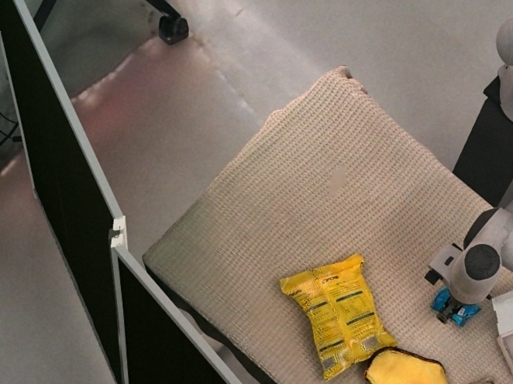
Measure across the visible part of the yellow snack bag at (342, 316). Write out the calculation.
True size ~ 21.4 cm
Endpoints: (319, 267), (363, 359)
Size in the image = sqrt((363 - 319)**2 + (359 - 267)**2) = 102 px
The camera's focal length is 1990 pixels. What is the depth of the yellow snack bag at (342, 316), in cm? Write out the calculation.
Depth = focal length * true size / size in the image = 1990 * 21.4 / 102 = 417.5 cm
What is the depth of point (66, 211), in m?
4.12
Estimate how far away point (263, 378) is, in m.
4.19
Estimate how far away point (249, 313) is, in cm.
414.8
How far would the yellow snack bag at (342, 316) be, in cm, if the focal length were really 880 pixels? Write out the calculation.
Depth = focal length * true size / size in the image = 880 * 21.4 / 102 = 184.6 cm
